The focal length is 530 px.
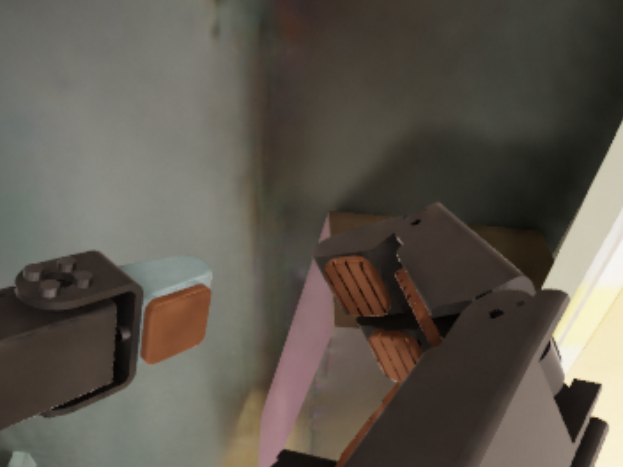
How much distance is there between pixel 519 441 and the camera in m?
0.067

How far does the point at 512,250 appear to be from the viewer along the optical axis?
114.7 cm

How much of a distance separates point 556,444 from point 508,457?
1.3 cm

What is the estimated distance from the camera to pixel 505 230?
1195 millimetres

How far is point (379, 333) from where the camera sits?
0.143m

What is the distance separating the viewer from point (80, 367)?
0.116 m

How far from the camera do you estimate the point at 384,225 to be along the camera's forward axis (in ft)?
0.443

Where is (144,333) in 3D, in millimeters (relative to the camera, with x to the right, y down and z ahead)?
(-40, 24, 127)

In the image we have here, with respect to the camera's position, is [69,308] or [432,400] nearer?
[432,400]

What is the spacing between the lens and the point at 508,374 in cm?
6.9

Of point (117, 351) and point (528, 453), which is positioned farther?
point (117, 351)

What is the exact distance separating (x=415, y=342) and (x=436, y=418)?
0.227 ft

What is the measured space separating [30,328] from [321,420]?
111.0cm

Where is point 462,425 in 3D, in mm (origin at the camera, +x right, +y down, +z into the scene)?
(19, 24, 66)

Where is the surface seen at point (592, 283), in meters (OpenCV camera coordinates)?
(0.130, 0.024, 0.245)

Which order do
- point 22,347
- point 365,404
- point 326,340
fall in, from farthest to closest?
point 365,404, point 326,340, point 22,347

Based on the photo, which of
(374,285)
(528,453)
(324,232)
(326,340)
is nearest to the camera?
(528,453)

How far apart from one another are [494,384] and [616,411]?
1.005 ft

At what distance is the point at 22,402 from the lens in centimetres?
10.9

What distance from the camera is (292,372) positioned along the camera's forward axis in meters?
1.277

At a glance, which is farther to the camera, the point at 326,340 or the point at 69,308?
the point at 326,340
